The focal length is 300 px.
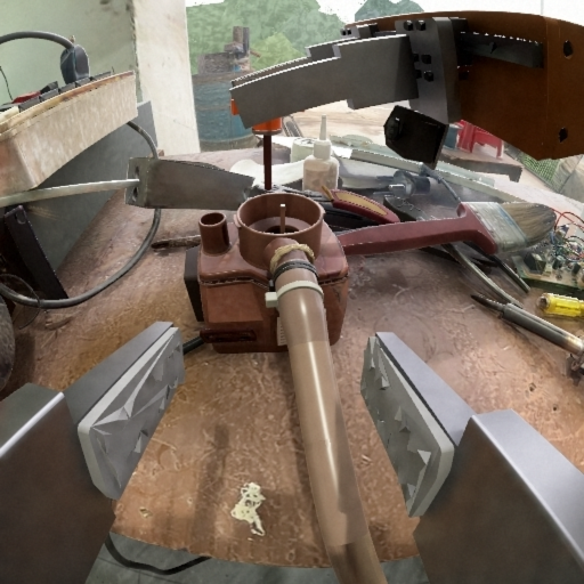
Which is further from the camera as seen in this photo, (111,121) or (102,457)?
(111,121)

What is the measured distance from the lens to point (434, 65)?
0.070m

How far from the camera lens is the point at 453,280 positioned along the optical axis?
22.5 centimetres

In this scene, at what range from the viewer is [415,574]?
0.538 meters

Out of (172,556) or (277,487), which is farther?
(172,556)

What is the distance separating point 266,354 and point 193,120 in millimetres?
746

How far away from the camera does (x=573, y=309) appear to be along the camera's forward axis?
0.183 metres

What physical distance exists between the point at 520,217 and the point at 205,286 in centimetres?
28.4

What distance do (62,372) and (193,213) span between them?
0.197 m

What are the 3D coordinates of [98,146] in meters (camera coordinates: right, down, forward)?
(-0.210, -0.158, 0.252)

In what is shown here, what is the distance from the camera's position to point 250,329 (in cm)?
15.6

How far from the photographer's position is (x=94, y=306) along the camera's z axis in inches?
7.76

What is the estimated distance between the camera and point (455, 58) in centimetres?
6.4

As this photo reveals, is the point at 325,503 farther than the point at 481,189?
No

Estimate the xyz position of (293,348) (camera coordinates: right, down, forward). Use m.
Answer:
(0.001, 0.021, 0.109)

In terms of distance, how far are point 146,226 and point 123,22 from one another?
405 mm

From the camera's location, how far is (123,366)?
4.4 cm
